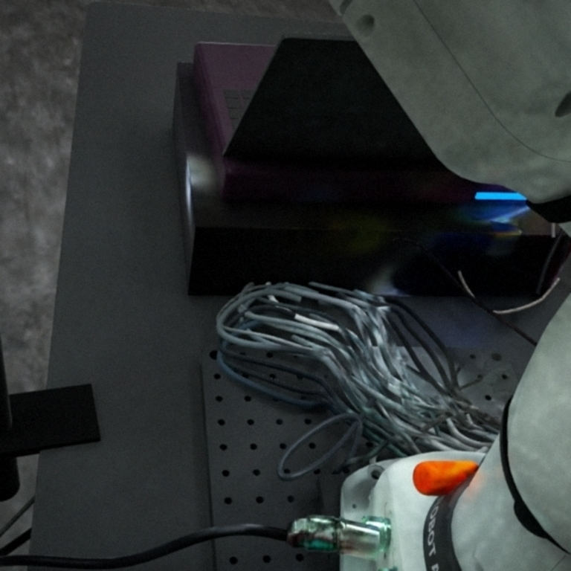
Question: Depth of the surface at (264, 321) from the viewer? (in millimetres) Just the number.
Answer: 780

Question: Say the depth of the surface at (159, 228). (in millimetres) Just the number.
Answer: 897

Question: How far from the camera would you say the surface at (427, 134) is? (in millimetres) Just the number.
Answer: 329

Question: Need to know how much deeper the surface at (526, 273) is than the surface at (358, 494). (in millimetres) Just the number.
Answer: 247

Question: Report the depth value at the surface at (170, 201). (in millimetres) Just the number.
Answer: 933

